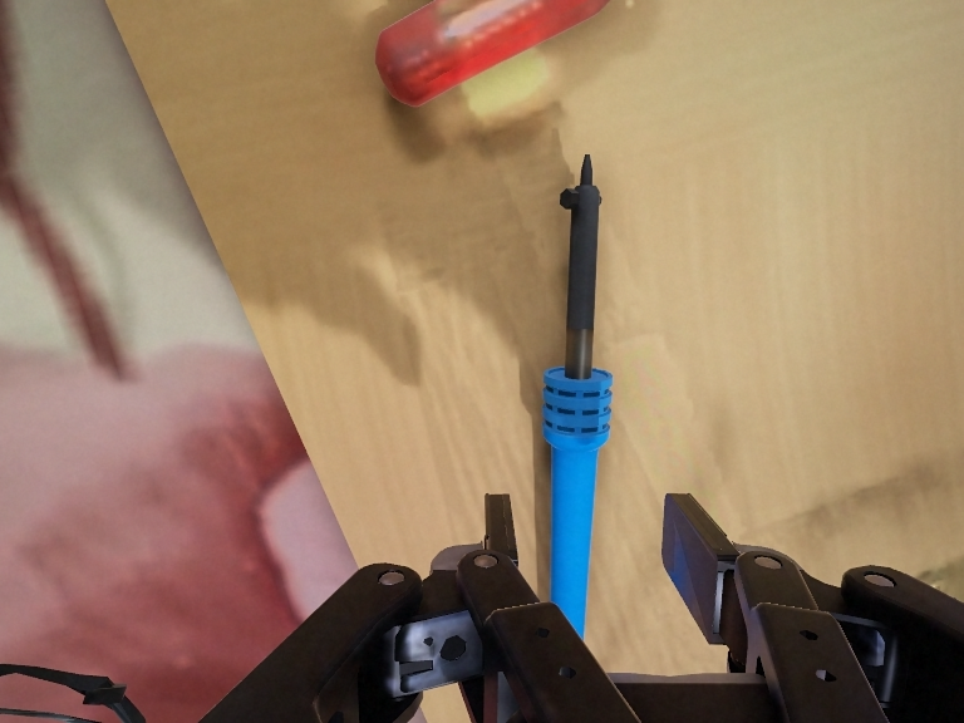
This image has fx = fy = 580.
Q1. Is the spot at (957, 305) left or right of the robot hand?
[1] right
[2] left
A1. 1

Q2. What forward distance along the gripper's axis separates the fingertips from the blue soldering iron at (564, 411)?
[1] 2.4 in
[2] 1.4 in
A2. 2

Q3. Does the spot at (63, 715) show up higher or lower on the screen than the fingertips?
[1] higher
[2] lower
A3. 2

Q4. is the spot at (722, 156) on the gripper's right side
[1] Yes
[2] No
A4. 1

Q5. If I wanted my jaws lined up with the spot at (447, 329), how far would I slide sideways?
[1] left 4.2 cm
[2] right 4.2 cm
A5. 1

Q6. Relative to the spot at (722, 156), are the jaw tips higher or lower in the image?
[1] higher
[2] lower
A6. 2

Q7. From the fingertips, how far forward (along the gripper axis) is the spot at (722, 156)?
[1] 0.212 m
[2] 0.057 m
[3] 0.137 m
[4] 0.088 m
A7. 2

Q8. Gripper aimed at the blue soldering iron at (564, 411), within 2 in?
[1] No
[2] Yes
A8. 2

